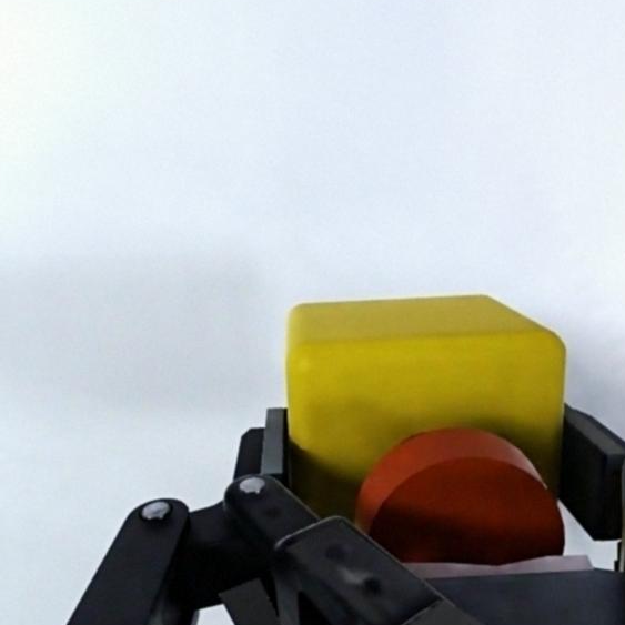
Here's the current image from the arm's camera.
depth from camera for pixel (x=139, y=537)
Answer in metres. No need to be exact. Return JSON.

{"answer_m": 0.10}

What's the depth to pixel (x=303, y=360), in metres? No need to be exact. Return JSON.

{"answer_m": 0.13}

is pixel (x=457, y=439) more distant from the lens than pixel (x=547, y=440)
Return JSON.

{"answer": false}

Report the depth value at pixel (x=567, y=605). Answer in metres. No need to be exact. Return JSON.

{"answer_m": 0.08}

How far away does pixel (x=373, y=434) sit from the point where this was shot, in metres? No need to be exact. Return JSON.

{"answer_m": 0.13}

